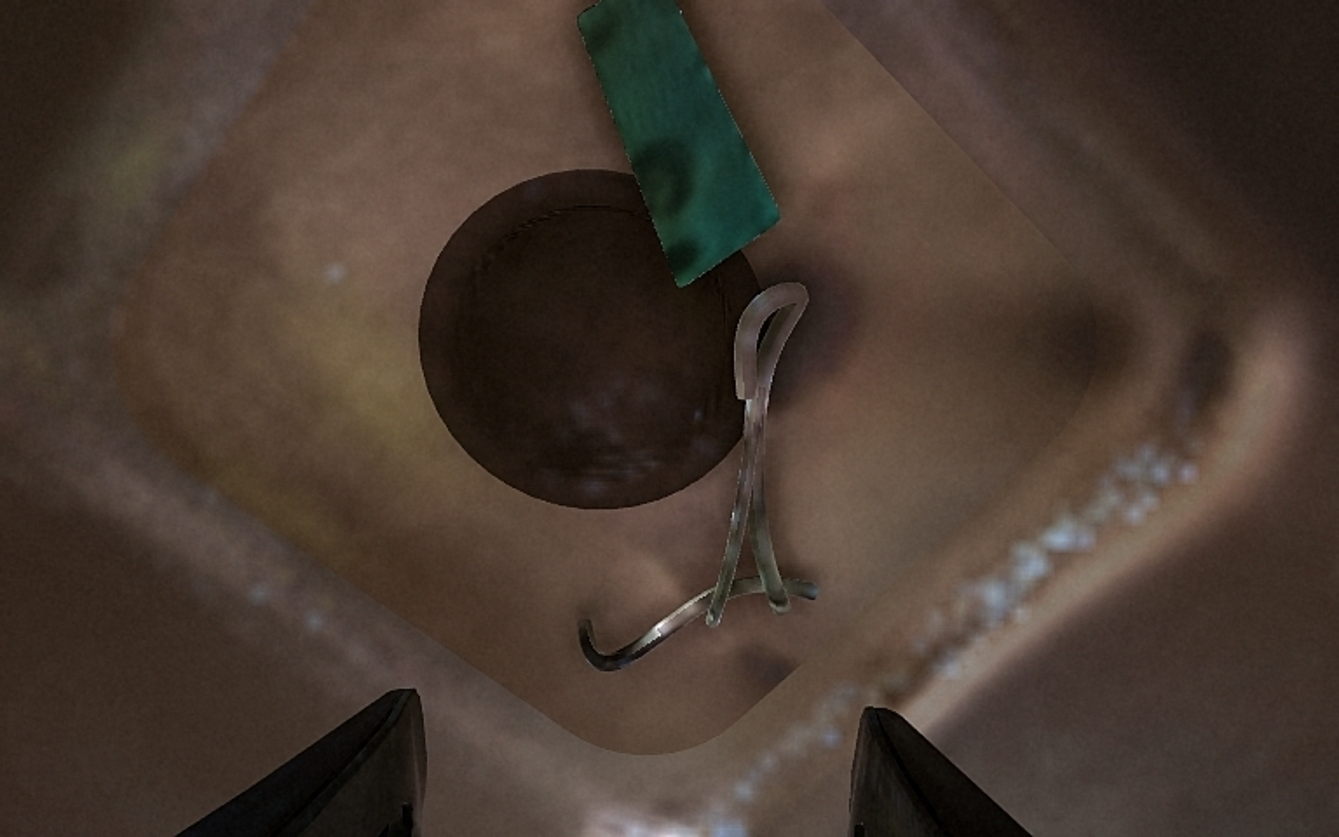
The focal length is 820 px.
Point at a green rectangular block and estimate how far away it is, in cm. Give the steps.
Position in the image: (700, 229)
Edge pixels: (625, 149), (728, 110)
Size in the image = √((728 - 625)² + (149 - 110)²) = 110 px
Actual size ≈ 2.7 cm
Depth = focal length × actual size / size in the image = 820 × 2.7 / 110 = 20.1 cm
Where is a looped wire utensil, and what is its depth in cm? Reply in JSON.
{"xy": [762, 363], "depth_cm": 22.7}
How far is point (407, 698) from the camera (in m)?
0.09
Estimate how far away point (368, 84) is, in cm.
20.8
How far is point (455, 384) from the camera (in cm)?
24.0
